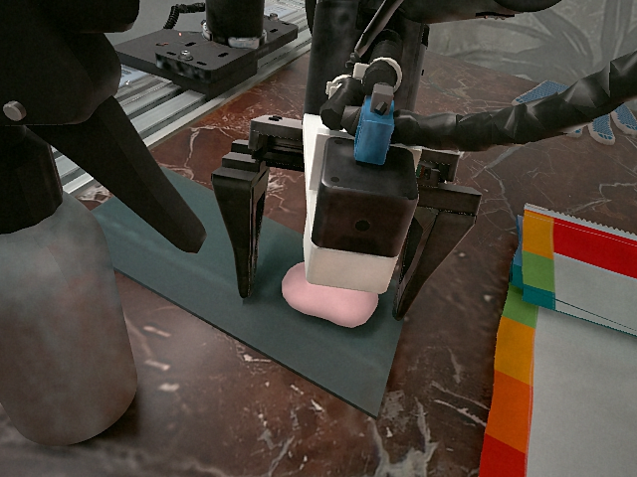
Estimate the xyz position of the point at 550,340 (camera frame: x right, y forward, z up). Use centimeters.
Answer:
(13.9, 26.9, -6.1)

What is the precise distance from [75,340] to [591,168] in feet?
1.60

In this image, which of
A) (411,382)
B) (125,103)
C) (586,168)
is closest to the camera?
(411,382)

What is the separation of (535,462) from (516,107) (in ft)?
0.58

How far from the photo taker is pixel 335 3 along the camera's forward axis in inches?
8.12

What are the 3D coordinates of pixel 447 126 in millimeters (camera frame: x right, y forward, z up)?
(37, 129, 32)

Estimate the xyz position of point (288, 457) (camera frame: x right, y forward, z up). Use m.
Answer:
(-0.014, 0.209, -0.099)

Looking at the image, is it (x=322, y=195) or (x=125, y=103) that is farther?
(x=125, y=103)

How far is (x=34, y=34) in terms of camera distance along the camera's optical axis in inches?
3.74

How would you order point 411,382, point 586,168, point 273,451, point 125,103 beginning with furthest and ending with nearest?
point 586,168 → point 125,103 → point 411,382 → point 273,451

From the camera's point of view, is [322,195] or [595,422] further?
[595,422]

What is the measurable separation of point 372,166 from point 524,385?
0.549 feet

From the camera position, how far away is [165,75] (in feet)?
1.58

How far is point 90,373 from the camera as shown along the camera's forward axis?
17.9cm

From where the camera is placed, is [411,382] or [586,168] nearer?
[411,382]

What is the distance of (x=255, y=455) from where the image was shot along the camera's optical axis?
0.21m

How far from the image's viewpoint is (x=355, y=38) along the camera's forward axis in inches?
8.06

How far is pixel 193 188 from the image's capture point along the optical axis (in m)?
0.35

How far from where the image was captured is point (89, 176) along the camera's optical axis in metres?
0.35

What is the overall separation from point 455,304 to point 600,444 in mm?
107

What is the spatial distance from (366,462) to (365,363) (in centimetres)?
5.1

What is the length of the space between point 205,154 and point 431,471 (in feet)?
0.96

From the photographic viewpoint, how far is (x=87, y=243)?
156mm
